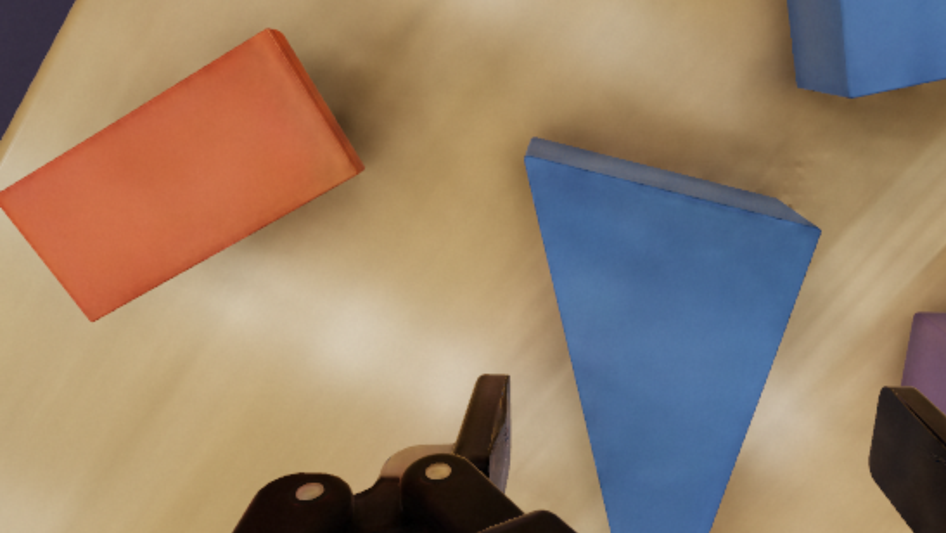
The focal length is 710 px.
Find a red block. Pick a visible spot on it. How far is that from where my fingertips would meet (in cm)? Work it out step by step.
Where the fingertips would meet: pixel (681, 396), depth: about 16.7 cm
Red block: pixel (85, 208), depth: about 16.6 cm
Forward = object depth - fingertip depth = 16.6 - 16.7 = -0.1 cm
Right of the fingertips: about -13.9 cm
Down from the fingertips: about -4.4 cm
Distance = sqrt(forward^2 + right^2 + down^2) = sqrt((-0.1)^2 + (-13.9)^2 + (-4.4)^2) = 14.6 cm
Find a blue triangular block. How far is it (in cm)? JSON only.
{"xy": [716, 279], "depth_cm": 17.5}
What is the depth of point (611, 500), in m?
0.195
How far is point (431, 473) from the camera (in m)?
0.110
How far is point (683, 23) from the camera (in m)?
0.192
